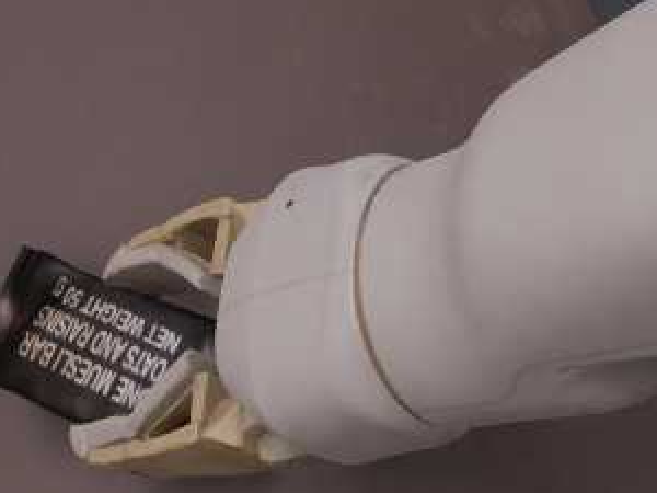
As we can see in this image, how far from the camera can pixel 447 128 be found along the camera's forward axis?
50.8cm

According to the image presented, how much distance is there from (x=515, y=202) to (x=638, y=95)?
34 millimetres

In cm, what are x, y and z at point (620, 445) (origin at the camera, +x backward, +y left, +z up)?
(-44.4, -12.9, -8.8)

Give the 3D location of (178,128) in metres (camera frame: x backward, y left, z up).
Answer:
(-0.518, 0.076, 0.059)

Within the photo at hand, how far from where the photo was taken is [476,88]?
0.515 metres

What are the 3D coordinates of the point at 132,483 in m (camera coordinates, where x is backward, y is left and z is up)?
(-0.451, 0.089, -0.107)

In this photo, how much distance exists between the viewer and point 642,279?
0.210m

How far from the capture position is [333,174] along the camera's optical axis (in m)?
0.305

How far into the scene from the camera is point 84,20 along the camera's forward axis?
545 mm

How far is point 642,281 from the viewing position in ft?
0.691

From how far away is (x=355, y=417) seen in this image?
0.942 feet

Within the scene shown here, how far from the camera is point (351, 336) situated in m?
0.278

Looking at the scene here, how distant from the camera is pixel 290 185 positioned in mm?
320
